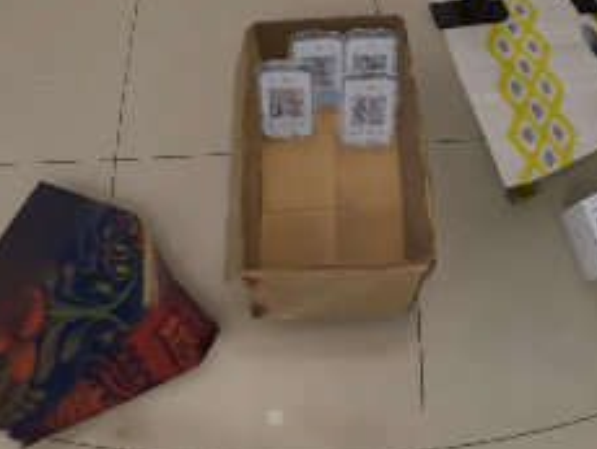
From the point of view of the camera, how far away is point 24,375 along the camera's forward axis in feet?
2.654

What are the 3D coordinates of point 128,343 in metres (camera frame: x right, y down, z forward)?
(-0.296, 0.222, 0.821)

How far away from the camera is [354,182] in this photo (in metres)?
0.936

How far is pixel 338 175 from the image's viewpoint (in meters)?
0.941

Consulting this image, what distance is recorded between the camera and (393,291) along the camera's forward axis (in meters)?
0.772

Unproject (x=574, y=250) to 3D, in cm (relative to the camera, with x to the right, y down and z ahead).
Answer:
(57.1, 7.5, 90.3)

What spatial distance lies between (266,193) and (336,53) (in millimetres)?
302

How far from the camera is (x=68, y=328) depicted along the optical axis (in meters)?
0.830

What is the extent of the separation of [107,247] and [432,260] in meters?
0.577

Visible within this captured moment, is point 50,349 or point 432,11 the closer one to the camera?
point 50,349

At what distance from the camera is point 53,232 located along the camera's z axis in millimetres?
880

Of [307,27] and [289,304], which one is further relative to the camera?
[307,27]

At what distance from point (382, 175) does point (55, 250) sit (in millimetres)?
656

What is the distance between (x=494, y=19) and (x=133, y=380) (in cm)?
109.5

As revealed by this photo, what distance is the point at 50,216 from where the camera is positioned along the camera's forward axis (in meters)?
0.890

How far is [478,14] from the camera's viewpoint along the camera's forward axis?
39.66 inches

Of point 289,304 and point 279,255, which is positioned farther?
point 279,255
